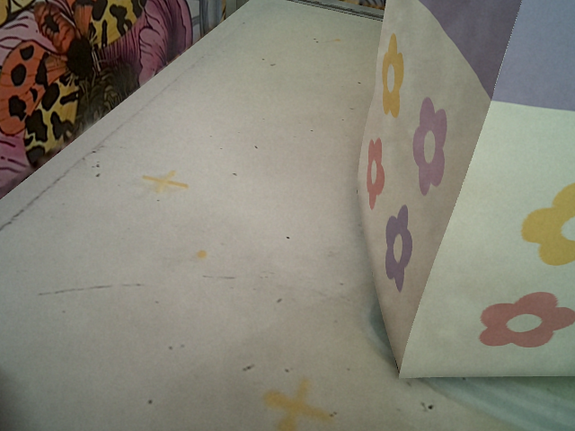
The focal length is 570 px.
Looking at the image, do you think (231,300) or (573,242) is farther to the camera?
(231,300)

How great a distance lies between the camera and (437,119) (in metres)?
0.175

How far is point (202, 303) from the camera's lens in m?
0.229

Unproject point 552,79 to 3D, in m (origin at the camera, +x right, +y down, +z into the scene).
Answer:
(0.061, -0.031, 0.132)

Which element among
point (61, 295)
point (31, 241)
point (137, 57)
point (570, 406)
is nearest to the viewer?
point (570, 406)

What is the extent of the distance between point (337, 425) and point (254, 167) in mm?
146

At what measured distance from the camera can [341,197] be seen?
0.285 metres

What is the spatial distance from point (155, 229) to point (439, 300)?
0.134 meters

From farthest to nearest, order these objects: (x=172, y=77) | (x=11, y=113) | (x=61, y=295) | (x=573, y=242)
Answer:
(x=172, y=77), (x=11, y=113), (x=61, y=295), (x=573, y=242)

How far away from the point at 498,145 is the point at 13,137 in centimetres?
27.9

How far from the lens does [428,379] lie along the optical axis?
8.28 inches

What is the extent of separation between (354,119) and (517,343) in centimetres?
18.0

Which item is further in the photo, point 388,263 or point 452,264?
point 388,263

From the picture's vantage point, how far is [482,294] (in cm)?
17.9

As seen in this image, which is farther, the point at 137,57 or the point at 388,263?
the point at 137,57

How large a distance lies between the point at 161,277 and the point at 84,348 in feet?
0.141

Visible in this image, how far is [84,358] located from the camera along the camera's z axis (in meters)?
0.206

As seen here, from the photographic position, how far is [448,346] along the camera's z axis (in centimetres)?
19.7

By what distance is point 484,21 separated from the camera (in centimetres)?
14.2

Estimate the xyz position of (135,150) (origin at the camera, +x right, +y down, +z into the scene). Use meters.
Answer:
(-0.081, -0.035, 0.303)

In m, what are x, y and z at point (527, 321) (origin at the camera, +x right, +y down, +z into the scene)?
(0.078, 0.034, 0.187)

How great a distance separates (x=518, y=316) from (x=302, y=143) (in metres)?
0.165

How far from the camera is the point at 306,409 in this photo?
0.198m
